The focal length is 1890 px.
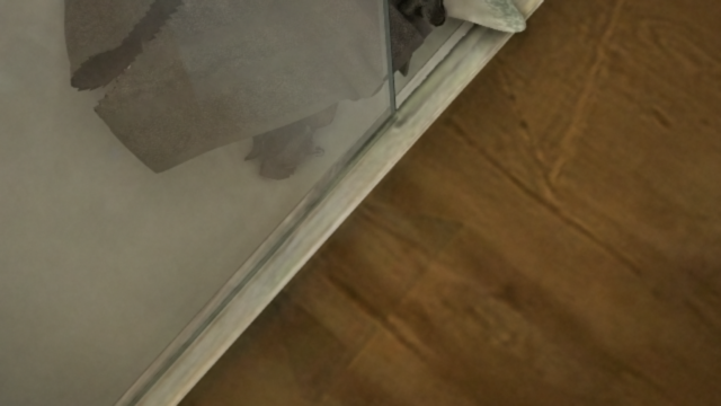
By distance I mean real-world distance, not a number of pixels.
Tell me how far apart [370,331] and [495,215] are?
0.222 meters

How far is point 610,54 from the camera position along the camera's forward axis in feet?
8.229

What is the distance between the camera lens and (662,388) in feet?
7.811

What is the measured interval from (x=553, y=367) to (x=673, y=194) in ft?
0.909

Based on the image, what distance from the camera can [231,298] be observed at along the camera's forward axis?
2416 mm

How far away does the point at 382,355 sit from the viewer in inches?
94.75

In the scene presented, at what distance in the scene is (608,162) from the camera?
2.466 m

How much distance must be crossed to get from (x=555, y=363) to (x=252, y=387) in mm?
385

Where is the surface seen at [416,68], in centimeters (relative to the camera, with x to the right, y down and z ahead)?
(7.4, -17.8, 249.9)

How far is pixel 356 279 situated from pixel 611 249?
0.330m

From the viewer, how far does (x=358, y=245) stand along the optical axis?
8.033 feet

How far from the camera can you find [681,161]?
246.3 cm

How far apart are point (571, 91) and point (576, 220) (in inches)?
6.93

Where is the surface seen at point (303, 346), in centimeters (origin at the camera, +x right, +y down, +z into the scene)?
(-7.3, 18.3, 241.4)

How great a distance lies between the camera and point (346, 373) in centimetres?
240.2

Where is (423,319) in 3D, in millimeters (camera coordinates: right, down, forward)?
(80, 149, 2418)

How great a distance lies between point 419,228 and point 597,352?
27.8 cm

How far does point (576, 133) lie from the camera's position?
8.134 ft
